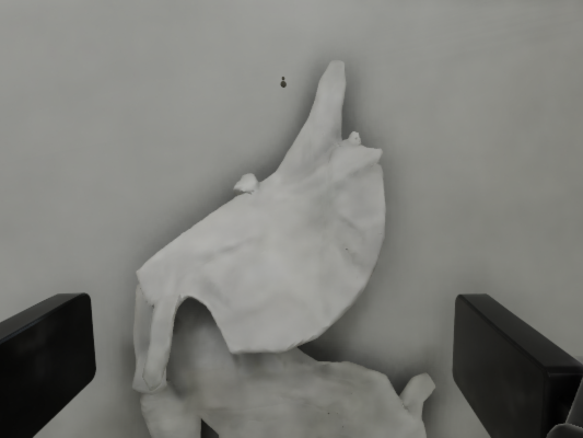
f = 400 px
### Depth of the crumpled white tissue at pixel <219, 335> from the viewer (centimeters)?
Approx. 10.8 centimeters

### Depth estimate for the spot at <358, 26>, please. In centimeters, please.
Approx. 11.5 centimeters

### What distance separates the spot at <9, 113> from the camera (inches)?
Approx. 4.8 inches

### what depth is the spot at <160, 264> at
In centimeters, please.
Approx. 10.2 centimeters

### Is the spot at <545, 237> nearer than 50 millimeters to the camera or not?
No

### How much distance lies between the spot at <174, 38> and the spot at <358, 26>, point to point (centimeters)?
Approx. 5.4 centimeters

